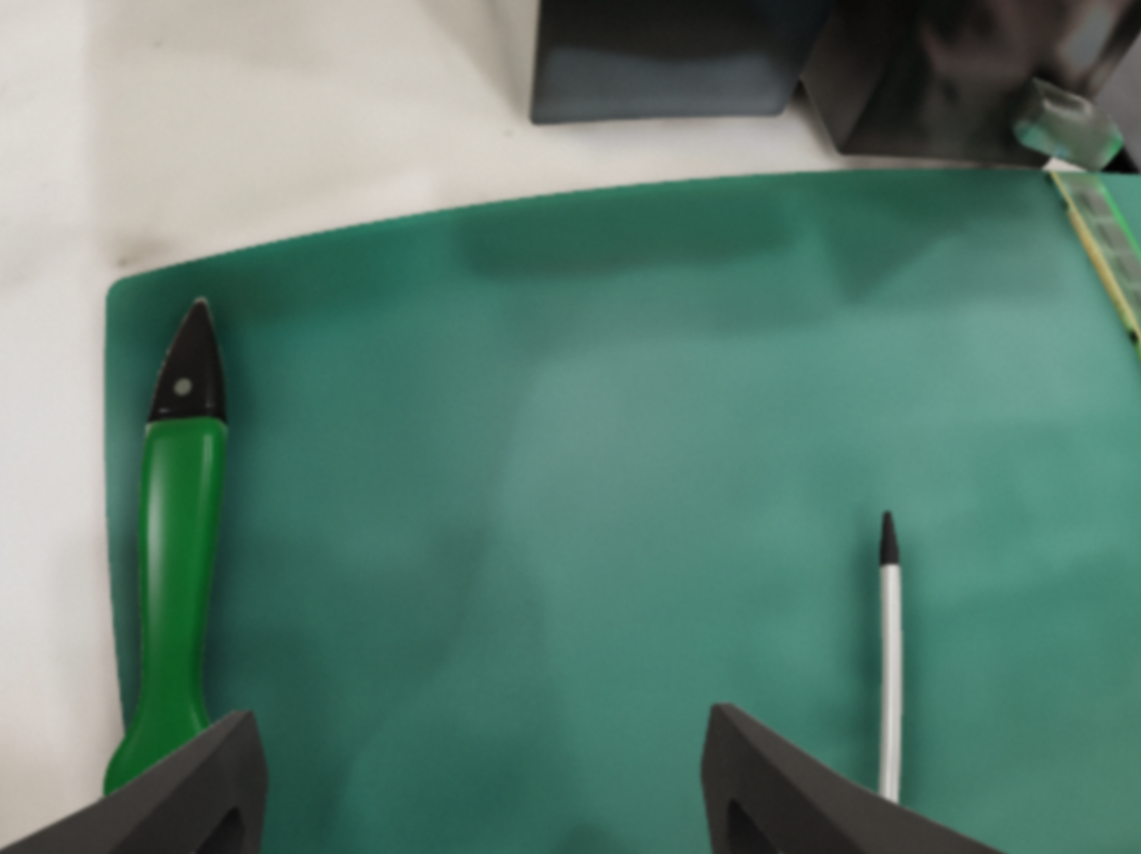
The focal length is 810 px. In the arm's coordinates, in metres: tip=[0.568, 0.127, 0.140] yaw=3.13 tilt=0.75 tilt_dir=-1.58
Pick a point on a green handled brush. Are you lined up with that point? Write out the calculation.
Green handled brush: at (165, 622)
Where the gripper would land, going straight down: (488, 746)
Offset right in the image ≈ -0.074 m
Offset up in the image ≈ 0.027 m
Image right, in the arm's axes = (cos(yaw), sin(yaw)) = (cos(3.13), sin(3.13)) = (-1.000, 0.012)
Image up, in the arm's axes = (-sin(yaw), cos(yaw)) = (-0.012, -1.000)
Move = offset right × image right + offset up × image up = -0.074 × (-1.000, 0.012) + 0.027 × (-0.012, -1.000) = (0.074, -0.028) m
Goal = tip + move = (0.568, 0.127) + (0.074, -0.028) = (0.642, 0.099) m
Distance to move = √(0.074² + (-0.028)²) = 0.079 m
Lined up (within 0.02 m)? 0.079 ≥ 0.02, so no
